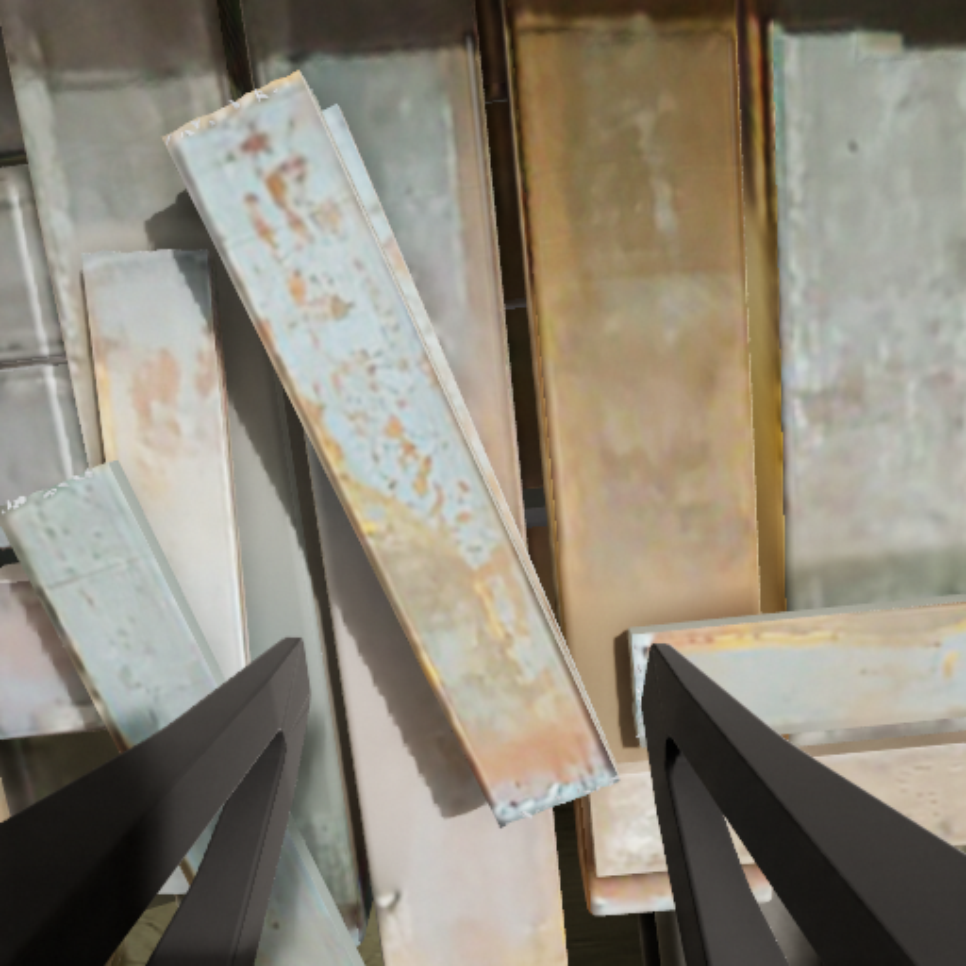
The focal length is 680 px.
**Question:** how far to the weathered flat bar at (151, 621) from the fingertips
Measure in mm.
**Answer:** 158

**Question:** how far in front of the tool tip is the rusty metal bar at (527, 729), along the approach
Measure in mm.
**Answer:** 67

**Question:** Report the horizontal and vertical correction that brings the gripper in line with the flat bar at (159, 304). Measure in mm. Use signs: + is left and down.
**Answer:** 103, -29

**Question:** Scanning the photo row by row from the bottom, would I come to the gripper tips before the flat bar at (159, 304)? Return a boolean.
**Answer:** True

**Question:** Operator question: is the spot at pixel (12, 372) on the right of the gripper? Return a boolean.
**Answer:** False

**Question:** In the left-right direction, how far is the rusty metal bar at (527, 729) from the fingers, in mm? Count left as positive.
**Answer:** -15

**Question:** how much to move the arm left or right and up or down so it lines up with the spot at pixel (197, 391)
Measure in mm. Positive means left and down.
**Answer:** 93, -3

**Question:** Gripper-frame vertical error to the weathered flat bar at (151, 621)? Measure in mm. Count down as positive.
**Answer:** 66

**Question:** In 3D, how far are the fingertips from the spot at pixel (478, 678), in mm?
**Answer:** 103

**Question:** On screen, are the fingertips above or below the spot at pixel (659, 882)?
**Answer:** Above

